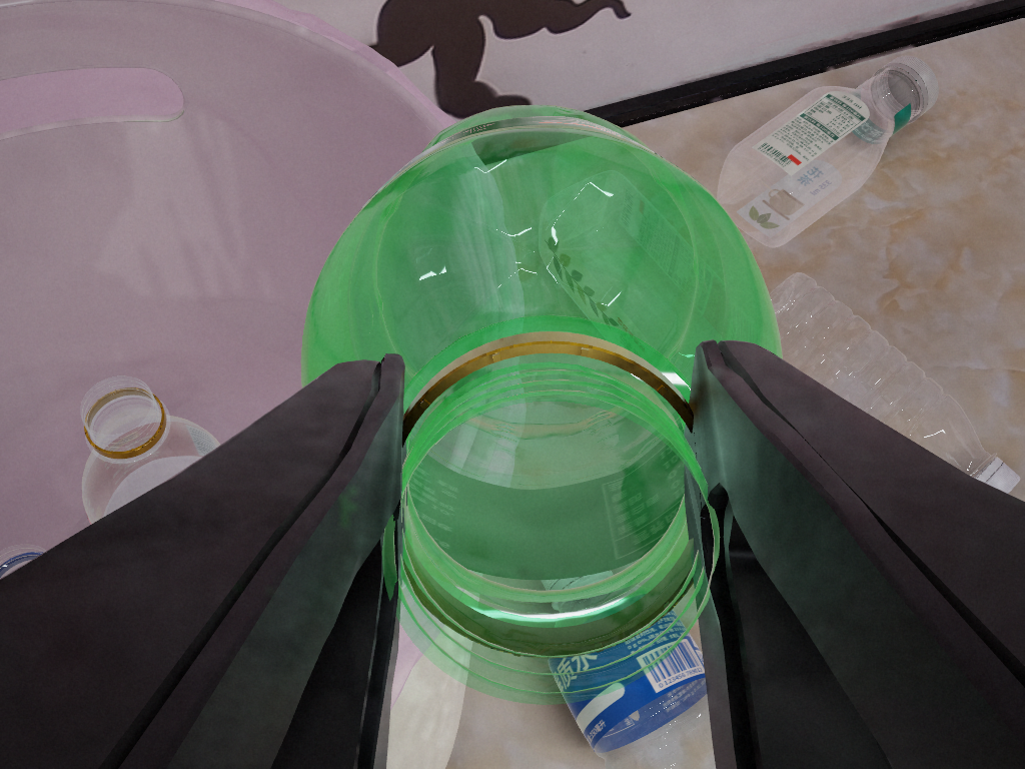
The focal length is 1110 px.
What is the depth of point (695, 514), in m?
0.093
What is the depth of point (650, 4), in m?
0.745
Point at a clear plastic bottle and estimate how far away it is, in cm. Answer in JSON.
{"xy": [812, 152], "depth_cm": 65.3}
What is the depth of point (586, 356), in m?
0.092
